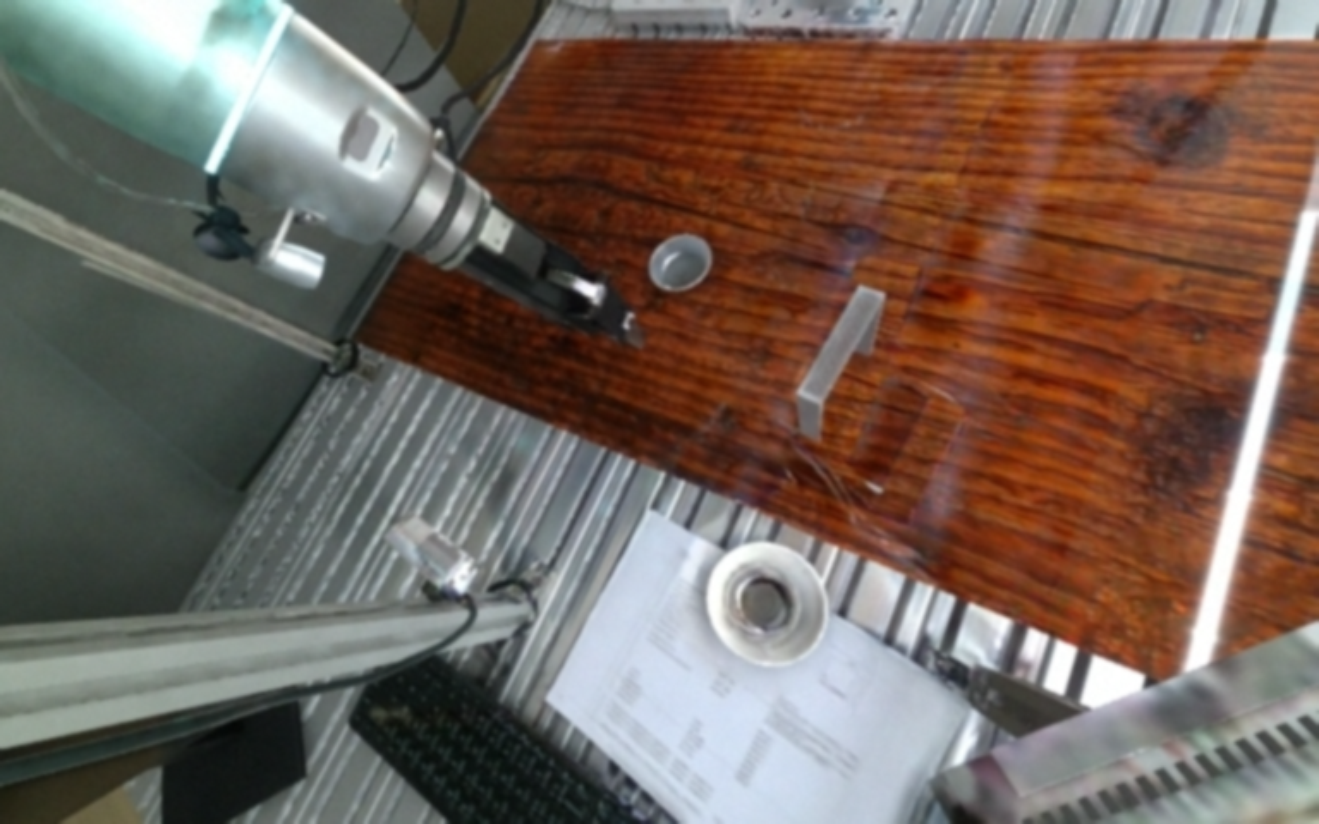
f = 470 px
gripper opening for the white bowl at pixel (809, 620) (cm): 10.1
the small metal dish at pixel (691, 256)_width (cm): 7.4
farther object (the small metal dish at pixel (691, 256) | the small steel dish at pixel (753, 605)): small metal dish
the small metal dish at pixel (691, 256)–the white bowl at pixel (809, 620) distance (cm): 41.7
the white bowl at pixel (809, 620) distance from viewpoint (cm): 39.9
